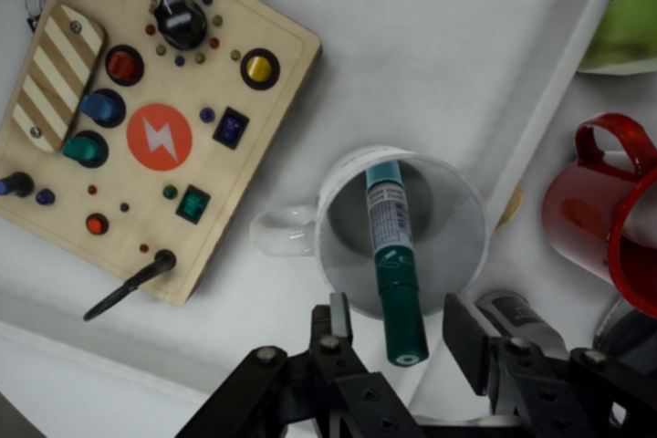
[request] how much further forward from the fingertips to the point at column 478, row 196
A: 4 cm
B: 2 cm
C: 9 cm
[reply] B
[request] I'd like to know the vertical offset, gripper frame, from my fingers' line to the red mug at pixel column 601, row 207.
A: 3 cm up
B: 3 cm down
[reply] A
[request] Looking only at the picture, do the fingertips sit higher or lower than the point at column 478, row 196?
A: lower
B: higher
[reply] A
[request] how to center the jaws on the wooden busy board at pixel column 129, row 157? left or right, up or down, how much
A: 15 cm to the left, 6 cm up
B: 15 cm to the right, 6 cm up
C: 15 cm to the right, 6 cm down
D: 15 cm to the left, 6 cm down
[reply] A
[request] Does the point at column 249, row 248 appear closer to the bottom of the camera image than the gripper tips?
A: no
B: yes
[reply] A
